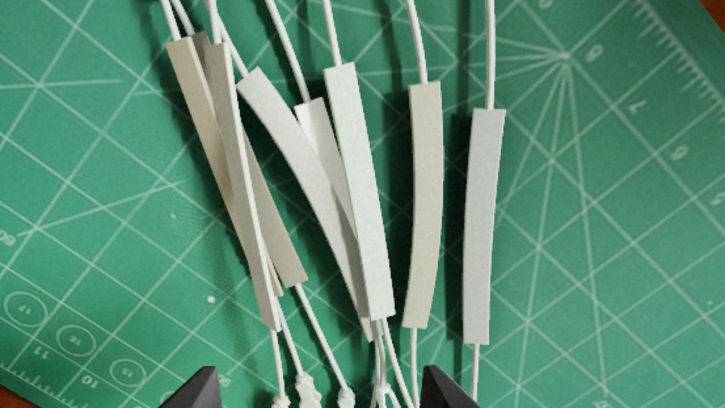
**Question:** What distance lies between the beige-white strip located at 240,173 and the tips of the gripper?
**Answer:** 7.9 centimeters.

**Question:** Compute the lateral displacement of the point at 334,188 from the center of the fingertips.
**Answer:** 0.5 centimeters to the right.

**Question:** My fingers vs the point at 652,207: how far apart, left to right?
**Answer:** 12.3 centimeters to the right.

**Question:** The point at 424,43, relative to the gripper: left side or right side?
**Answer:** Right.

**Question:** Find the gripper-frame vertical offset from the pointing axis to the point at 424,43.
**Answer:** 6.1 centimeters up.

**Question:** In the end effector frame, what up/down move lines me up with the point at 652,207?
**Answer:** 0.3 centimeters up.

